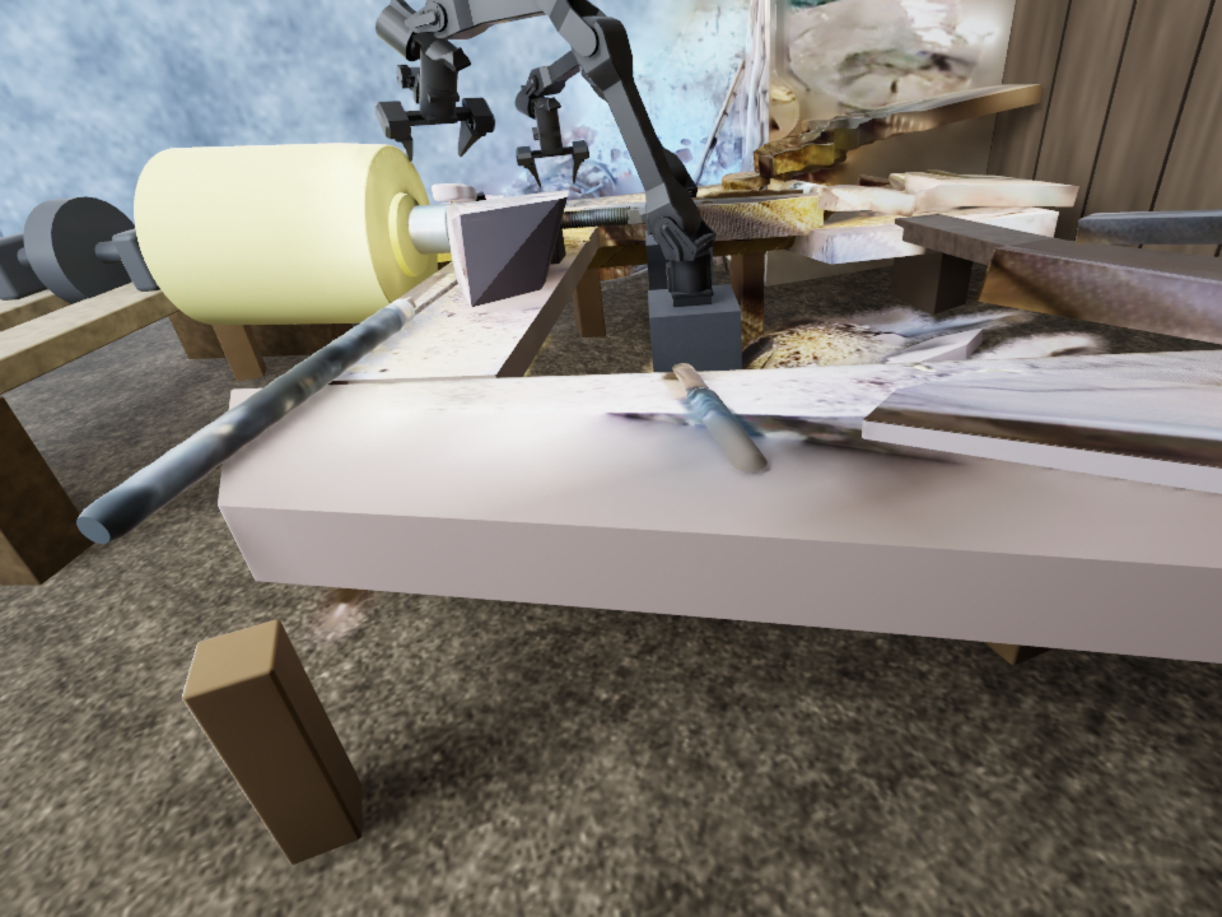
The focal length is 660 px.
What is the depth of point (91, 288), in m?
1.35
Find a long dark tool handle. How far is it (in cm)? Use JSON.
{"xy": [307, 378], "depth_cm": 81.2}
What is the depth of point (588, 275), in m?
1.79
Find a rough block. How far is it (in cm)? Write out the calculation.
Location: (519, 234)
Edge pixels: (451, 256), (554, 243)
Span in pixels = √((554 − 451)² + (256 − 243)²) = 104 px
Actual span ≈ 17.5 cm
Distance = focal length × actual span / span in pixels = 660 × 17.5 / 104 = 111.1 cm
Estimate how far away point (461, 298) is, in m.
1.15
